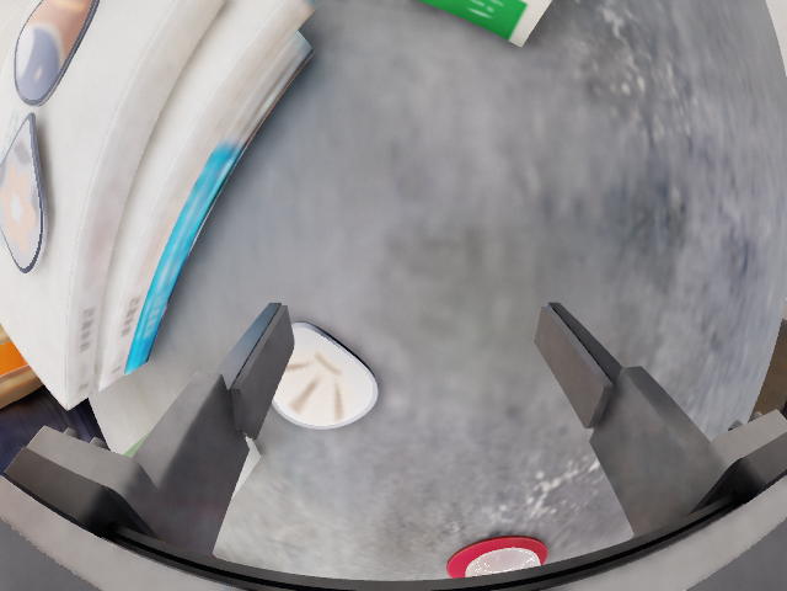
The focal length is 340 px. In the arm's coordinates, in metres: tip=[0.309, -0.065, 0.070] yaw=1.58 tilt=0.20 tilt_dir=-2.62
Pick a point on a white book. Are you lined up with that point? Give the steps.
White book: pixel (198, 115)
Going straight down, the gripper lands at: (421, 283)
Offset right in the image ≈ -0.081 m
Offset up in the image ≈ 0.076 m
Image right, in the arm's axes = (cos(yaw), sin(yaw)) = (cos(1.58), sin(1.58)) = (-0.009, 1.000)
Image up, in the arm's axes = (-sin(yaw), cos(yaw)) = (-1.000, -0.009)
Move = offset right × image right + offset up × image up = -0.081 × (-0.009, 1.000) + 0.076 × (-1.000, -0.009) = (-0.075, -0.082) m
Target = tip + move = (0.309, -0.065) + (-0.075, -0.082) = (0.234, -0.147) m
Length of the move = √((-0.075)² + (-0.082)²) = 0.111 m
Lined up (within 0.02 m)? 0.111 ≥ 0.02, so no
